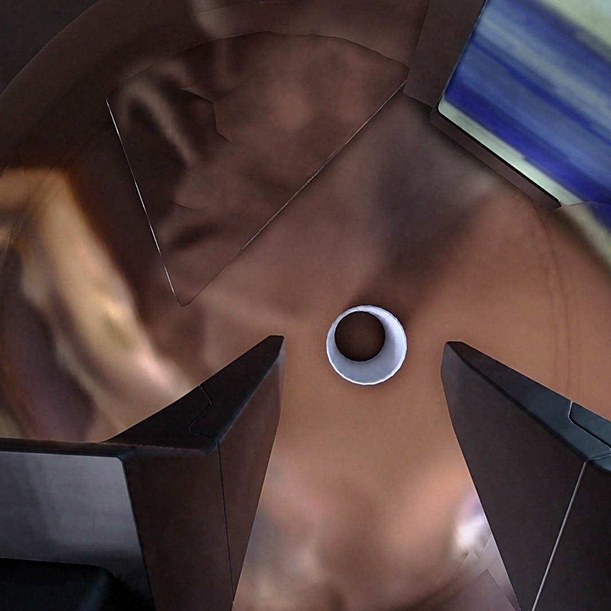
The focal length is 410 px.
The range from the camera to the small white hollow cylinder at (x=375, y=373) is 0.118 m.
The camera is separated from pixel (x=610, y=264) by 0.112 m.
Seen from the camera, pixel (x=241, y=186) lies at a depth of 0.122 m.
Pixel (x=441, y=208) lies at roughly 0.128 m from the camera.
